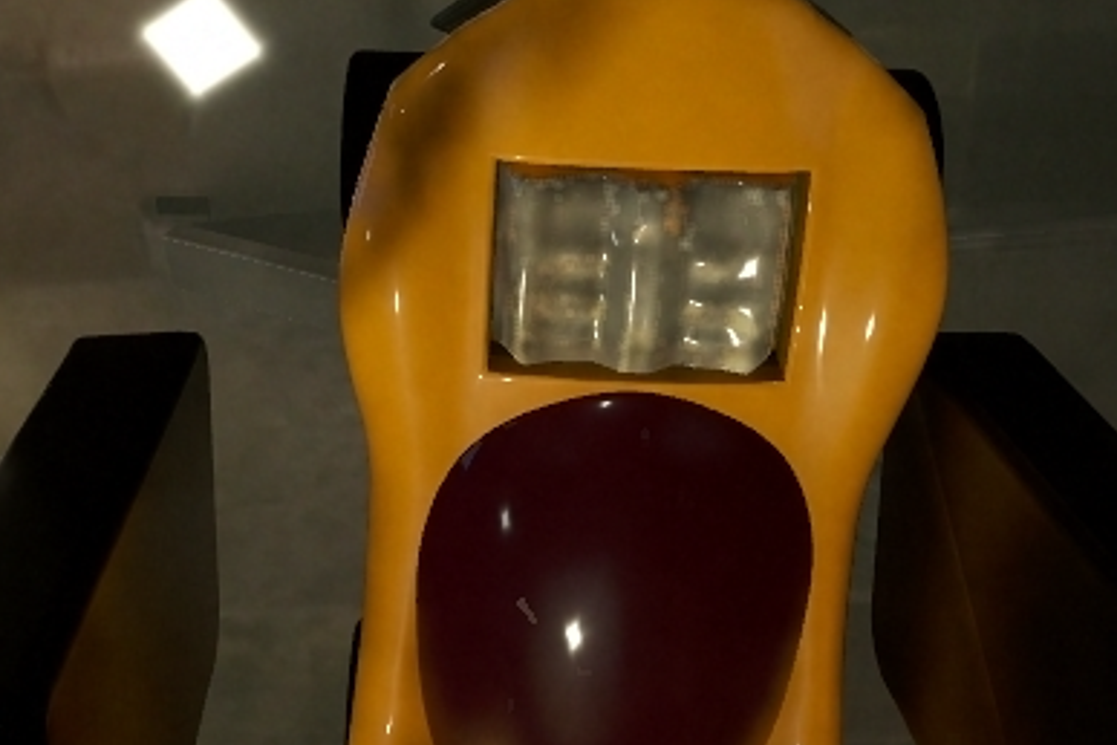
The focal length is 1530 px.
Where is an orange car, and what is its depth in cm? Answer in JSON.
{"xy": [561, 402], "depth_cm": 7.8}
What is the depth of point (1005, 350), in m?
0.083
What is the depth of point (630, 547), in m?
0.078
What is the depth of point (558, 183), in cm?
7.4
